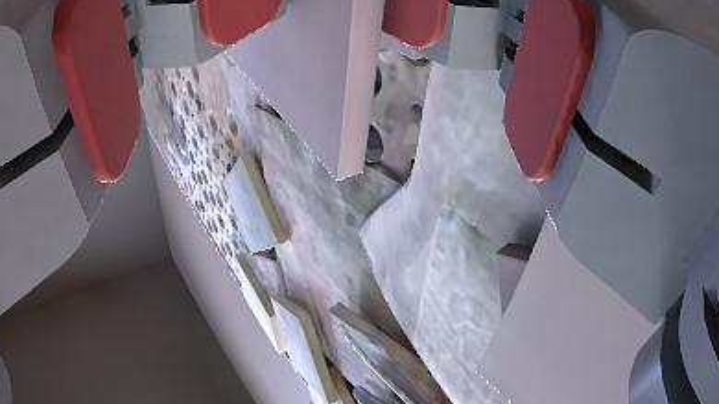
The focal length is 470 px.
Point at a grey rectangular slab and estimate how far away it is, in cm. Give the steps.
Pixel: (242, 183)
Edge pixels: (234, 164), (269, 247)
Apparent size = √((269 − 234)² + (247 − 164)²) = 90 px
True size ≈ 9.9 cm
Depth = focal length × true size / apparent size = 470 × 9.9 / 90 = 51.7 cm
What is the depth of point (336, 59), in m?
0.118
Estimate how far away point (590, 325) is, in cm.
11.7
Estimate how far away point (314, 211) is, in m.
0.398
